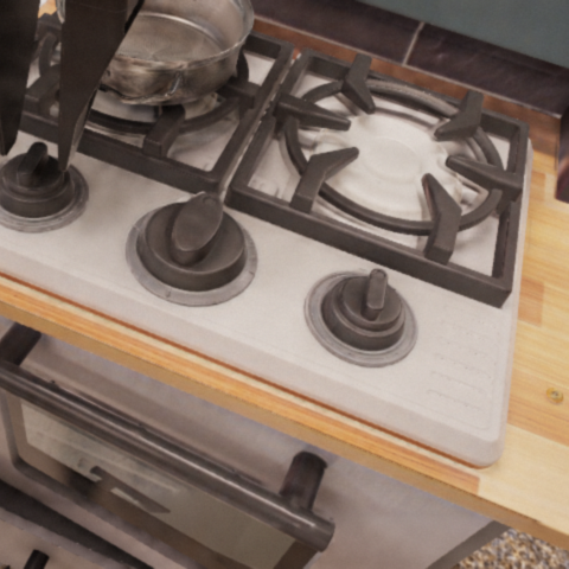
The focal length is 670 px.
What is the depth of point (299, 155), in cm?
33.1
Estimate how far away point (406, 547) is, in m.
0.332
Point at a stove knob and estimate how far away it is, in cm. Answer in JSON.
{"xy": [33, 180], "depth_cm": 29.4}
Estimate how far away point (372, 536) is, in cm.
34.0
